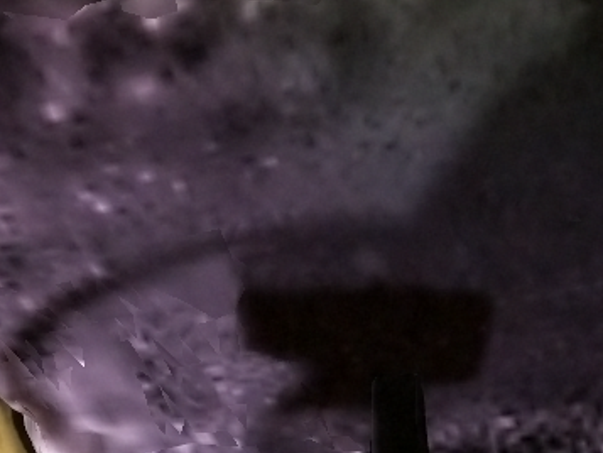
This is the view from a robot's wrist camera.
Now determine: pixel (92, 61) or pixel (235, 411), which is farther from the camera? -> pixel (235, 411)
Is pixel (168, 95) out past 0.076 m from the camera? -> Yep.
Tell me the distance from the viewpoint to pixel (478, 146). (in meters) -> 0.196
What's the depth to pixel (397, 32), in meters? -> 0.189
Please verify whether the lens is less than 0.4 m from pixel (517, 311). -> Yep.
